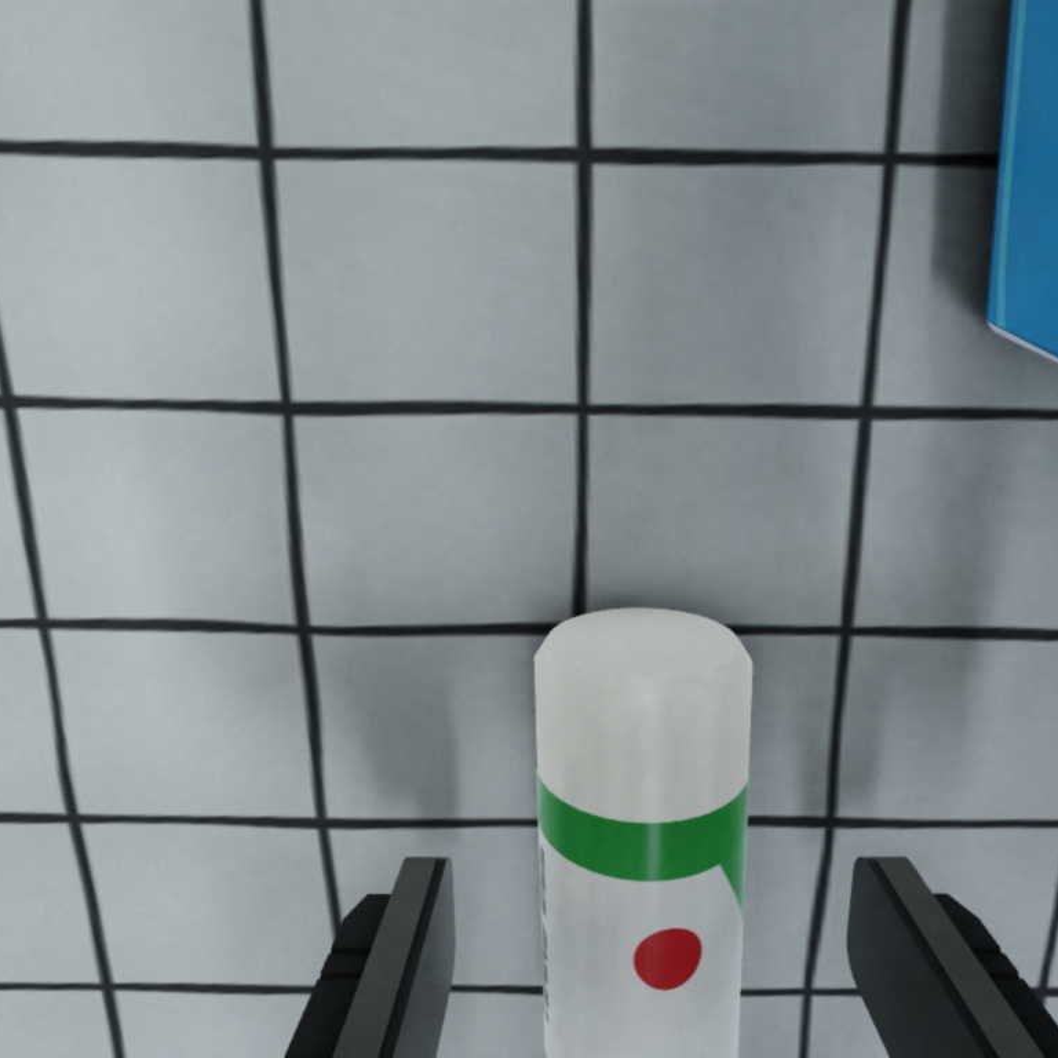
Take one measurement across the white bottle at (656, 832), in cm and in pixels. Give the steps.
True span ≈ 3.1 cm
Edge pixels: (538, 832), (746, 832)
Span in pixels = 746 - 538 = 208 px
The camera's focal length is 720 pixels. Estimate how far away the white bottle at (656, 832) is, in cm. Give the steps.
Distance from the camera = focal length × true span / span in pixels = 720 × 3.1 / 208 = 10.7 cm
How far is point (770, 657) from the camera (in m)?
0.128
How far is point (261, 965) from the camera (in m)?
0.141
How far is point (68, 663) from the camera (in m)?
0.127
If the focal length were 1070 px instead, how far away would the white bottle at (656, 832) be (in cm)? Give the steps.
Distance from the camera = focal length × true span / span in pixels = 1070 × 3.1 / 208 = 15.9 cm
